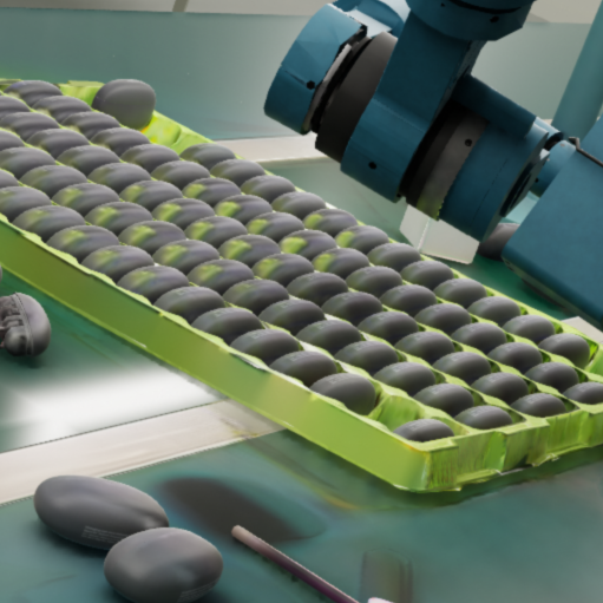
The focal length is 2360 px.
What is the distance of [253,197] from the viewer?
175.2cm

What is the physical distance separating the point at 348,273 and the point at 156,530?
56.8 centimetres

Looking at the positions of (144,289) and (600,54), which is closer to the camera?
(144,289)

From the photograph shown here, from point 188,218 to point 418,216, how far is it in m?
0.303

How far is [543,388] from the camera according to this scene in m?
1.580

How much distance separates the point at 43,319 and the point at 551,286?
0.361 meters

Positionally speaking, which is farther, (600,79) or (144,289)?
(600,79)

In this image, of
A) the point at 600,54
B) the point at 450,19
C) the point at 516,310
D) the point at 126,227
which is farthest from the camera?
the point at 600,54

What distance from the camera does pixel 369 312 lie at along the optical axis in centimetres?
161.1

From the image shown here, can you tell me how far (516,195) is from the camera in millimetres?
1324

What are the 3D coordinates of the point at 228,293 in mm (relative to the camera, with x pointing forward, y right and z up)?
(1545, -48, 5)

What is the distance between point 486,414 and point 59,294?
0.923 feet

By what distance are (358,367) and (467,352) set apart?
0.109 m

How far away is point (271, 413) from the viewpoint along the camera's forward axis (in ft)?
4.655

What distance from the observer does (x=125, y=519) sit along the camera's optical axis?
1164 mm

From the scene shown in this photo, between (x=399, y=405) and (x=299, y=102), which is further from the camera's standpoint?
(x=399, y=405)

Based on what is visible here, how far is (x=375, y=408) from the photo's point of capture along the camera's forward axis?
1.459 meters

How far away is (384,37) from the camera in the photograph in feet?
4.368

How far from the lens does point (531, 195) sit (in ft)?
6.991

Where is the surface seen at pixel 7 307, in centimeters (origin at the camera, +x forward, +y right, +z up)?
(140.4, -17.5, -0.4)

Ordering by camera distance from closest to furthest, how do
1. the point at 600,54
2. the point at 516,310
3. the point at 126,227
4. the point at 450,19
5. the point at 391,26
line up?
the point at 450,19, the point at 391,26, the point at 126,227, the point at 516,310, the point at 600,54

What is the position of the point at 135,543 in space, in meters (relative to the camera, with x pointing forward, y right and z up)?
(1.132, -0.080, -0.116)

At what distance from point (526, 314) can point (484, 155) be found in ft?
1.507
